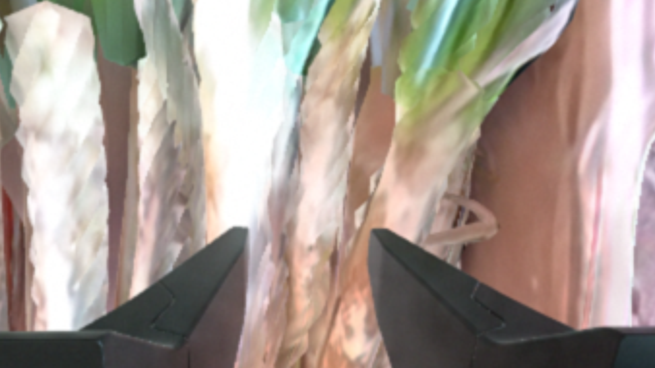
Between the spot at pixel (x=475, y=231) and the onion at (x=322, y=33), how far is it?
A. 80mm B. 31mm C. 19mm D. 50mm
A. 80mm
Is the onion at (x=322, y=33) at less than 60mm from the camera?
A. Yes B. No
B. No
Along the viewing direction, how far away is the spot at pixel (x=103, y=35)?
A. 338mm B. 155mm
B. 155mm
Compared with the spot at pixel (x=227, y=324), is the spot at pixel (x=181, y=320) closer to the camera?
A. Yes B. No
A. Yes
